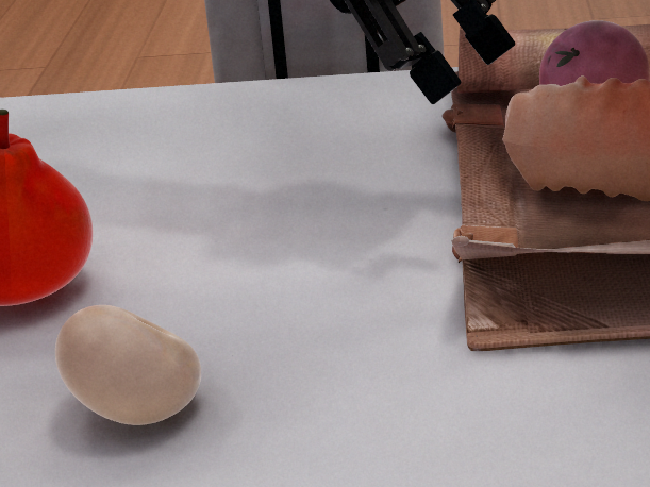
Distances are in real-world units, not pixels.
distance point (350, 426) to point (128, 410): 9.4 centimeters
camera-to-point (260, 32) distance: 129.8 centimeters
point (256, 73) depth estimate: 131.4 centimeters
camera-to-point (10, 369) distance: 74.4 centimeters
